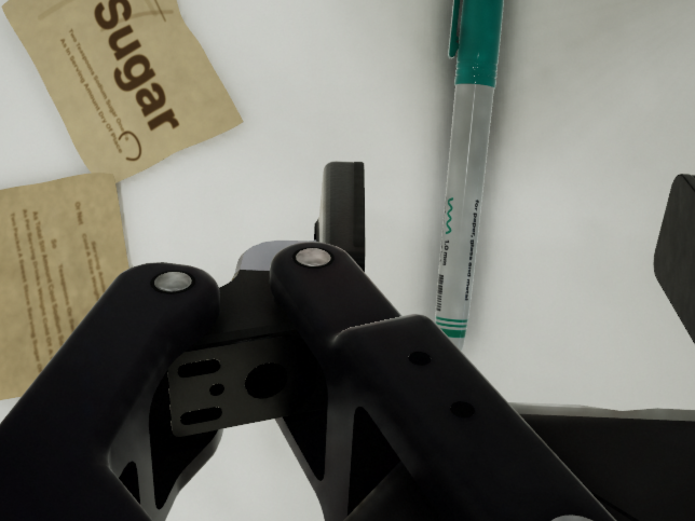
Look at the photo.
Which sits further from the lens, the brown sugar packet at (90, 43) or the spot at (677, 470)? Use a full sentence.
Of the spot at (677, 470) and the brown sugar packet at (90, 43), the camera is farther from the brown sugar packet at (90, 43).
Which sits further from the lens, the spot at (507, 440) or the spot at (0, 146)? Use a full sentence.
Of the spot at (0, 146) and the spot at (507, 440), the camera is farther from the spot at (0, 146).
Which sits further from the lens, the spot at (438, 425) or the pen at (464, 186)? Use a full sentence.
Of the pen at (464, 186) and the spot at (438, 425), the camera is farther from the pen at (464, 186).
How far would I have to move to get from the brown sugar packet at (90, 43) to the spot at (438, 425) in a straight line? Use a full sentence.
Measured point to point, the brown sugar packet at (90, 43) and the spot at (438, 425) are 21.2cm apart.
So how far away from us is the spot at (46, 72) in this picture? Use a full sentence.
The camera sees the spot at (46, 72) at a depth of 25.9cm.
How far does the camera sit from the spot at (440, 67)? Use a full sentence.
Along the camera's viewing axis, the spot at (440, 67) is 26.6cm out.
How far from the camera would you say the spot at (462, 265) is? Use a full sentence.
Seen from the camera, the spot at (462, 265) lies at a depth of 25.8cm.
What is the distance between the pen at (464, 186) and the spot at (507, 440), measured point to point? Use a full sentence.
The pen at (464, 186) and the spot at (507, 440) sit about 18.1cm from each other.
